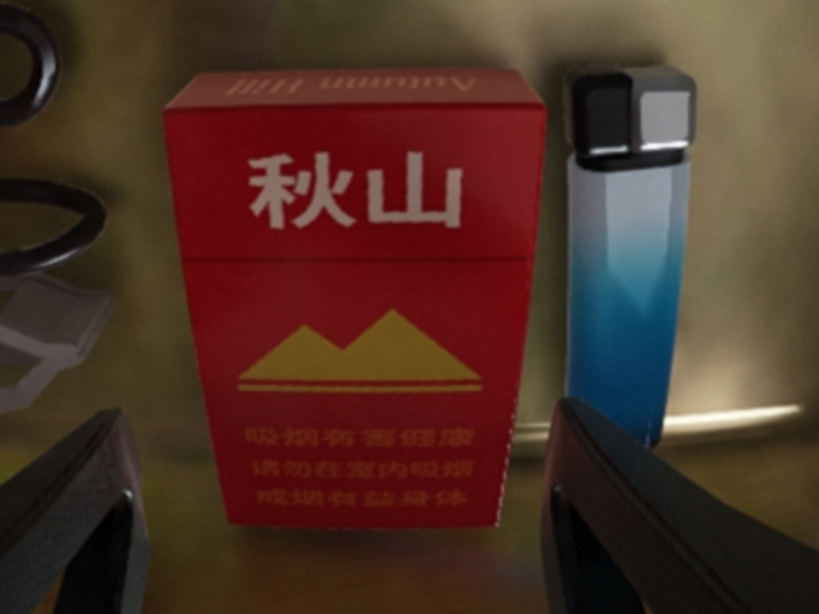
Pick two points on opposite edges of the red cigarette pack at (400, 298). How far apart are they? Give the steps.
Real span ≈ 5.4 cm
Endpoints: (186, 298), (529, 298)
Apparent span = 529 - 186 = 343 px
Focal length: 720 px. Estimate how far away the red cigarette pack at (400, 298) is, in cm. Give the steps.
Distance from the camera = focal length × real span / apparent span = 720 × 5.4 / 343 = 11.3 cm
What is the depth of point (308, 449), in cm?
12.5
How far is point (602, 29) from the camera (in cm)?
11.5
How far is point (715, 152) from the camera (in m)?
0.123
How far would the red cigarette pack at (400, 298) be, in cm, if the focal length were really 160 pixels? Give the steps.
Distance from the camera = focal length × real span / apparent span = 160 × 5.4 / 343 = 2.5 cm
